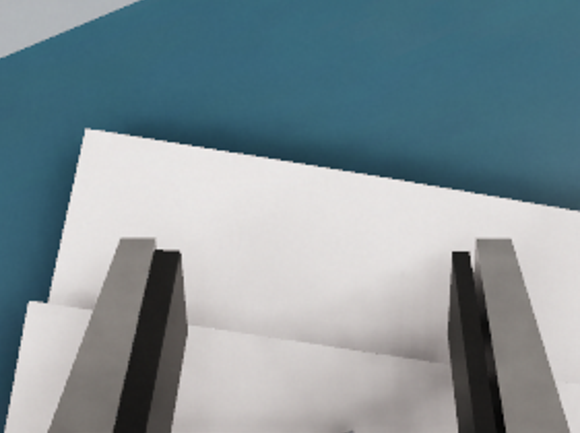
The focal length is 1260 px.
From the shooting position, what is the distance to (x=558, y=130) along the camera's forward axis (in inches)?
6.73

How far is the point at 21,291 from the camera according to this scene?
17.1 centimetres

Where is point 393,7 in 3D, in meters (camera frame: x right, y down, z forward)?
(0.014, -0.029, 0.173)

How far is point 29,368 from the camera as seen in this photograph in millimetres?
158

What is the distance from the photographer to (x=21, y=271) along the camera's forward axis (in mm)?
172

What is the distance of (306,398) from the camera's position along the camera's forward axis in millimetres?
156

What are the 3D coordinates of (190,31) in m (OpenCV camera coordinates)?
(-0.014, -0.025, 0.174)

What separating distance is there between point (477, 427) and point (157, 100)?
7.5cm

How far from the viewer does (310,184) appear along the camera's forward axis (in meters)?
0.163

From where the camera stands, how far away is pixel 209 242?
6.42 inches

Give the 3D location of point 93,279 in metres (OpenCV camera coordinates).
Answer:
(-0.025, 0.008, 0.163)

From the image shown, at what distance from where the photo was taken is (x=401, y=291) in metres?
0.161

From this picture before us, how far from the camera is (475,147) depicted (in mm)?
171
